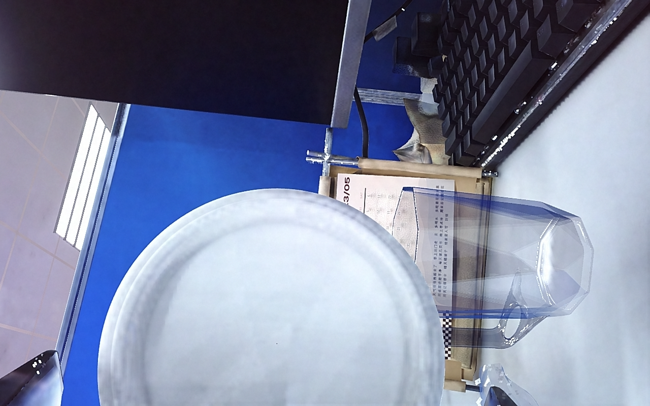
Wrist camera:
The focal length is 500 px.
Operator: How far back from the lens is the transparent plastic cup at column 545, row 272?
Robot: I'd say 27.7 centimeters.
Operator: Which is nearest the camera out of the spot at column 191, row 369 and the spot at column 613, row 1?
Robot: Should be the spot at column 191, row 369.
Operator: What is the distance between the spot at column 29, row 70 and the transparent plastic cup at column 545, row 272, measured point to point?
Robot: The distance is about 43.6 centimeters.
Operator: The spot at column 613, row 1 is how far from the spot at column 187, row 335?
Robot: Close to 26.2 centimeters.
Operator: Is the spot at column 111, row 181 nearer to the camera than the spot at column 599, row 54, or the other way round?
Robot: The spot at column 599, row 54.
Operator: Tell me the distance from the viewpoint to the spot at column 187, row 335.
Robot: Approximately 10.2 centimeters.
Operator: Need depth of the spot at column 29, row 70 from the camera.
Robot: Depth: 43.7 centimeters.
Operator: How far does the camera sit from the spot at column 10, row 392?
Robot: I'd say 8.8 centimeters.
